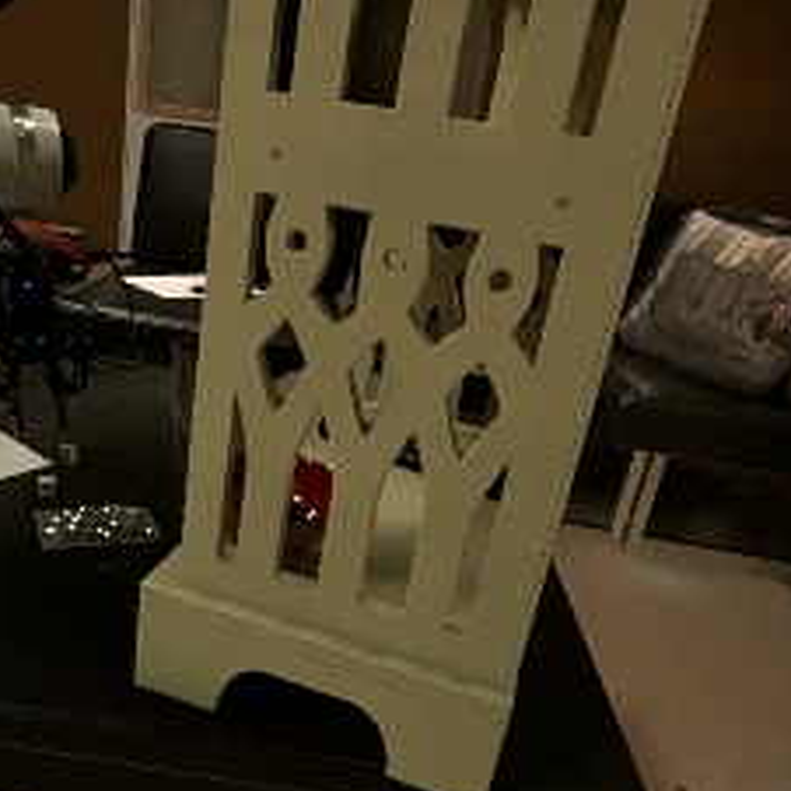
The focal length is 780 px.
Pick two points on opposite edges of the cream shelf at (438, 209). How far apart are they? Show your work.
Real span ≈ 23.9 cm
Opposite edges: (217, 147), (633, 264)
Span in the image = √((633 − 217)² + (264 − 147)²) = 432 px
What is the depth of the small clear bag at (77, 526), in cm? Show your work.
Real span ≈ 10.8 cm
Opposite edges: (38, 530), (150, 521)
Span in the image = √((150 − 38)² + (530 − 521)²) = 112 px
Distance = focal length × real span ÷ span in the image = 780 × 10.8 ÷ 112 = 75.2 cm
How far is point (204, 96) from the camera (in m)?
0.455
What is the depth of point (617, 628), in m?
1.563
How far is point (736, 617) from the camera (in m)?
1.664
